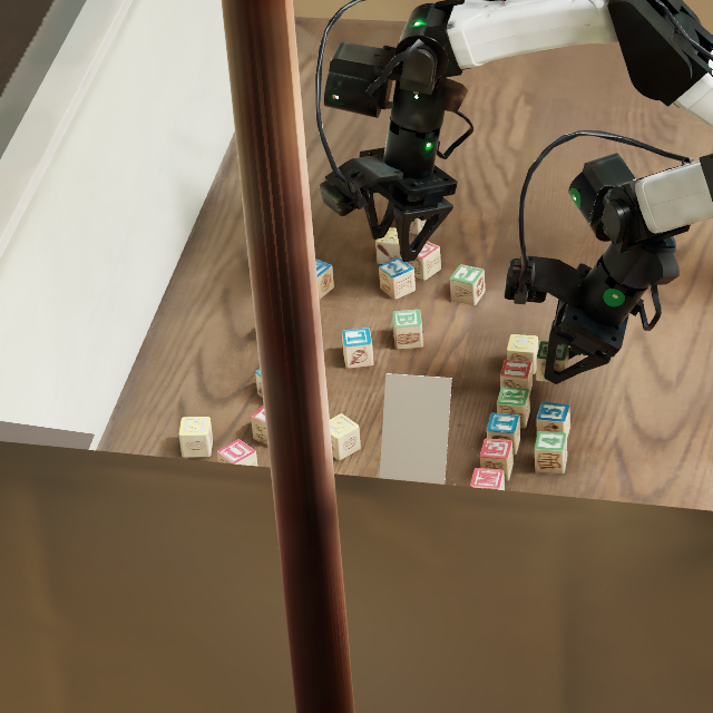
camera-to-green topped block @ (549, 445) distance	2.8 m
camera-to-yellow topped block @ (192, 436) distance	2.8 m
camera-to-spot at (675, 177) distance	2.6 m
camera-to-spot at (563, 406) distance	2.8 m
